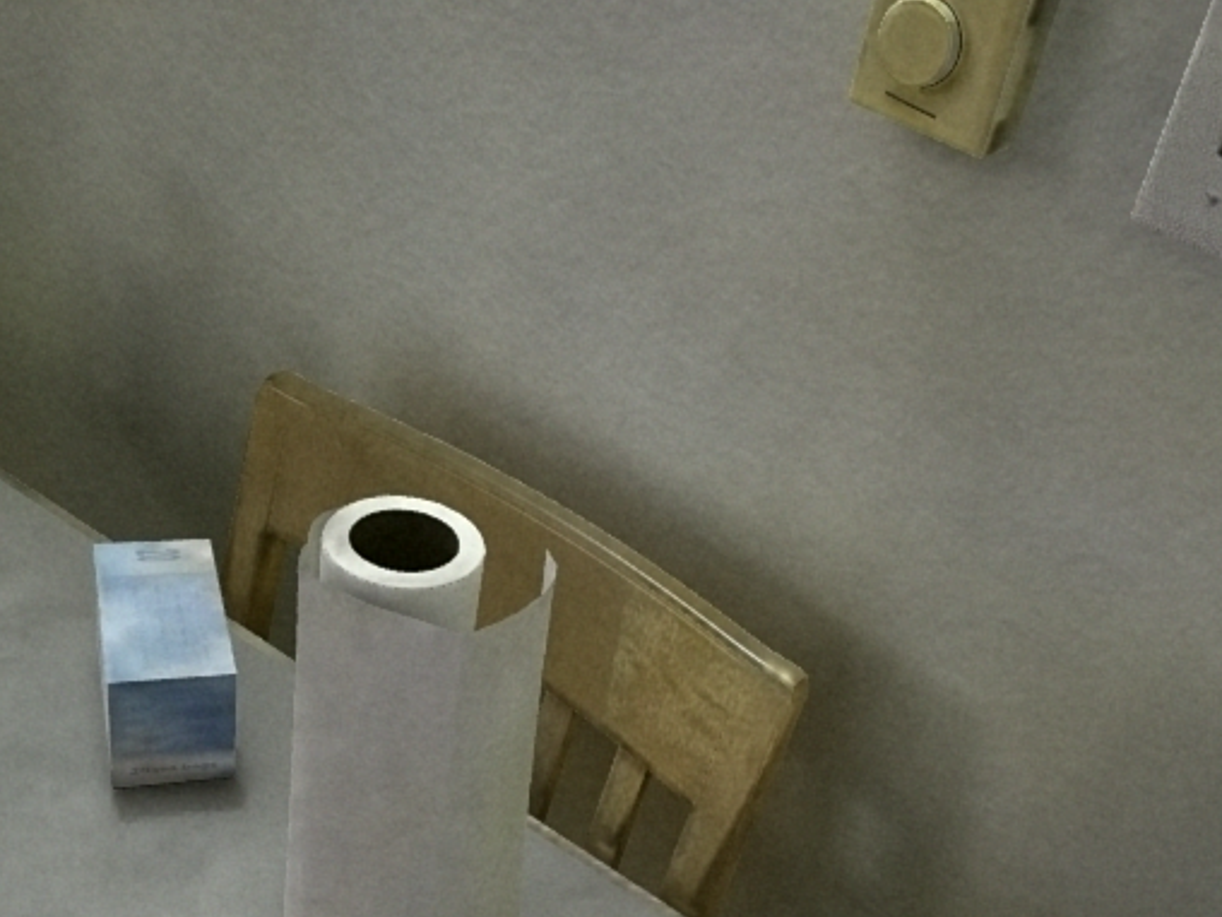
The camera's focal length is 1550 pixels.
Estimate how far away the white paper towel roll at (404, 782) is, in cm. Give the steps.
True span: about 10.4 cm
Opposite edges: (291, 771), (528, 795)
Span in the image = sqrt((528 - 291)^2 + (795 - 771)^2) = 238 px
Distance = focal length * true span / span in the image = 1550 * 10.4 / 238 = 67.7 cm
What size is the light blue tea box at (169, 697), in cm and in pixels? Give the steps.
True span: about 14.7 cm
Opposite edges: (155, 541), (178, 782)
Span in the image = sqrt((178 - 155)^2 + (782 - 541)^2) = 242 px
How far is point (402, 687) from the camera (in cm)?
61.7
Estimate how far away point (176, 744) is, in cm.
86.4
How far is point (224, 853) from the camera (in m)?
0.851
